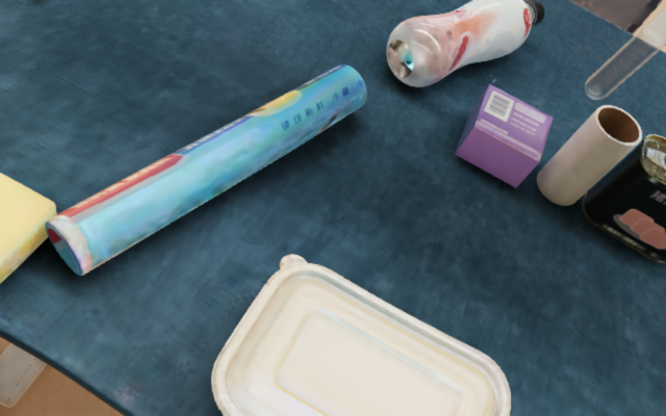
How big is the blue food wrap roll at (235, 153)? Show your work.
Actual size: about 29.3 cm
Endpoints: (57, 251), (365, 83)
Size in the image = sqrt((365 - 57)^2 + (251 - 83)^2) = 351 px
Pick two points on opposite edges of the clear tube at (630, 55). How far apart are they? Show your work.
Actual size: about 2.0 cm
Endpoints: (622, 46), (640, 66)
Size in the image = sqrt((640 - 622)^2 + (66 - 46)^2) = 27 px
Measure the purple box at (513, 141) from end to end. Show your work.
Actual size: about 8.3 cm
Endpoints: (468, 117), (541, 156)
Size in the image = sqrt((541 - 468)^2 + (156 - 117)^2) = 83 px
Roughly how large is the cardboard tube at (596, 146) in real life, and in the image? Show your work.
Actual size: about 10.6 cm
Endpoints: (546, 197), (629, 114)
Size in the image = sqrt((629 - 546)^2 + (197 - 114)^2) = 117 px
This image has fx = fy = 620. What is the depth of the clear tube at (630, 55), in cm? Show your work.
Distance = focal length * actual size / size in the image = 620 * 2.0 / 27 = 45.9 cm
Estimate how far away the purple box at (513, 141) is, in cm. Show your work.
Distance = focal length * actual size / size in the image = 620 * 8.3 / 83 = 62.0 cm
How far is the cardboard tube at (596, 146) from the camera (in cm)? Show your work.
Distance = focal length * actual size / size in the image = 620 * 10.6 / 117 = 56.2 cm
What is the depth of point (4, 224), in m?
0.41
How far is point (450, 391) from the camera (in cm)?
40.8
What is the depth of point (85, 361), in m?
0.41
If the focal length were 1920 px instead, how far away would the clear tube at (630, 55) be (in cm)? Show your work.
Distance = focal length * actual size / size in the image = 1920 * 2.0 / 27 = 142.2 cm
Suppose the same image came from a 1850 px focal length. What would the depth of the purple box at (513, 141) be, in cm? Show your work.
Distance = focal length * actual size / size in the image = 1850 * 8.3 / 83 = 185.0 cm
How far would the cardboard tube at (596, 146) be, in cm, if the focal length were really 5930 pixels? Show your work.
Distance = focal length * actual size / size in the image = 5930 * 10.6 / 117 = 537.2 cm
